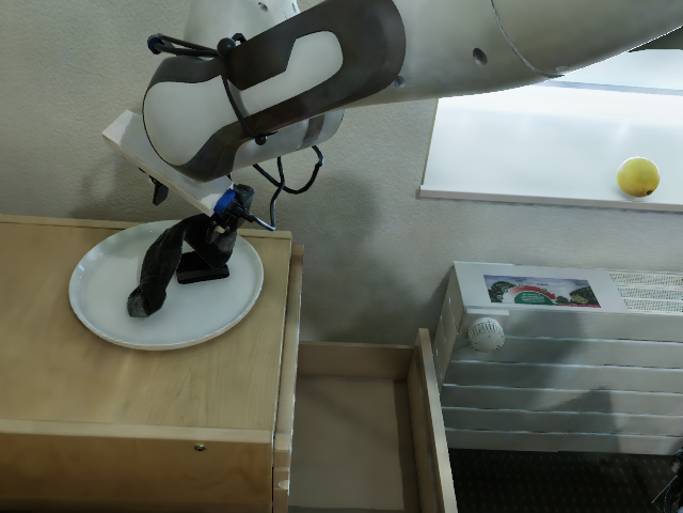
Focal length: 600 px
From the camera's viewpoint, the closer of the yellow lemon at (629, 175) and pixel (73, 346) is pixel (73, 346).
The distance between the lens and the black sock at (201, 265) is eighty-six centimetres.
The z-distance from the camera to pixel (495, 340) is one hundred five centimetres.
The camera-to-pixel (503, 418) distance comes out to one hundred twenty-seven centimetres.
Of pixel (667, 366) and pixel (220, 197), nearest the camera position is pixel (220, 197).
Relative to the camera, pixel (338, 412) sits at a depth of one hundred nine centimetres.
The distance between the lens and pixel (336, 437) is one hundred five centimetres.
